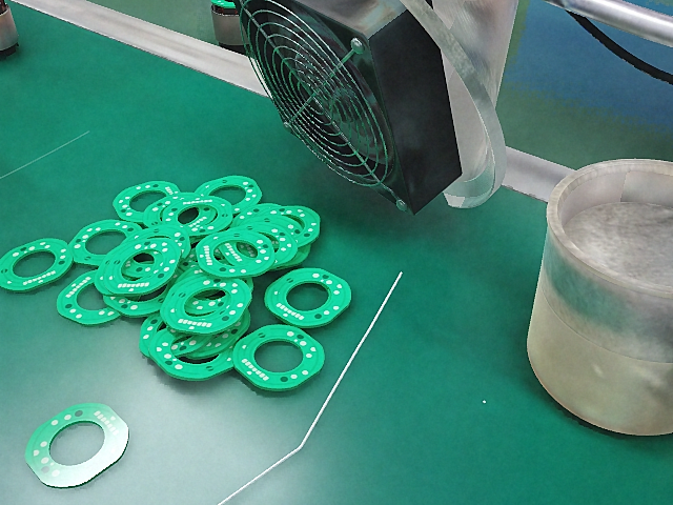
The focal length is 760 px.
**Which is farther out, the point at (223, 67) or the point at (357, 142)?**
the point at (223, 67)

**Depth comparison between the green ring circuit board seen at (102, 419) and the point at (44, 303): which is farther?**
the point at (44, 303)

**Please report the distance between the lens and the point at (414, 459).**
31.3 cm

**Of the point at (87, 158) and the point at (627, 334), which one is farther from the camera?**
the point at (87, 158)

